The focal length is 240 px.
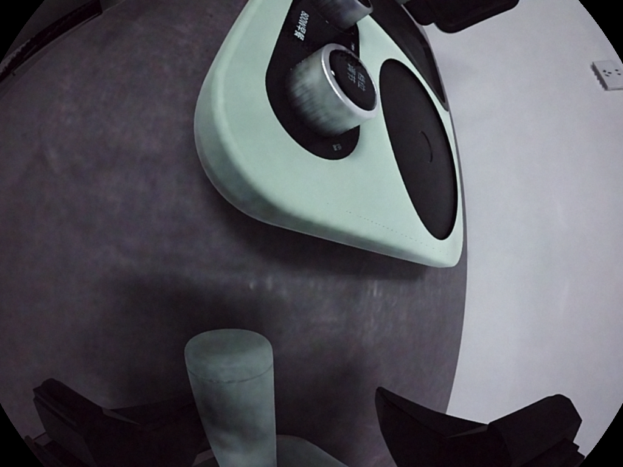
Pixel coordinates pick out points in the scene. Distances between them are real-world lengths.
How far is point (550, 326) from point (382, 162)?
1.664 feet

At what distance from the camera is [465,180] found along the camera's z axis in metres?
0.48

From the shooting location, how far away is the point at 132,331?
0.08 m

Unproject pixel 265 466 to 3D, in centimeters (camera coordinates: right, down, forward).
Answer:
(-1.9, 9.4, 6.5)

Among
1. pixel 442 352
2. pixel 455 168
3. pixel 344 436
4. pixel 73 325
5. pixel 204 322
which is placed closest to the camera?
pixel 73 325

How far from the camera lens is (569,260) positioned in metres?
0.28

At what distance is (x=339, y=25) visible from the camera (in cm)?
10.6

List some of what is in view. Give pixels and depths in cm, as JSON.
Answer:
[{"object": "green breakfast machine", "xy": [291, 106], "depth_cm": 7.8}]

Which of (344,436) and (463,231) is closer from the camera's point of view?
(344,436)

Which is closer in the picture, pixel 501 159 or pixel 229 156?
pixel 229 156

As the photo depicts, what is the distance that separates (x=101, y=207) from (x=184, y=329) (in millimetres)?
67

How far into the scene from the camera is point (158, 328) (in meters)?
0.09

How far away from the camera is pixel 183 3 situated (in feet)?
0.31

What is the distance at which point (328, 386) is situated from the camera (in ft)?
0.51

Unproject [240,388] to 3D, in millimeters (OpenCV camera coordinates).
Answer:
(-22, 48, 63)

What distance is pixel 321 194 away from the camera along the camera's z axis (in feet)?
0.28

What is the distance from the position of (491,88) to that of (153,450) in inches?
30.14

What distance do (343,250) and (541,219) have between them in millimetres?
467
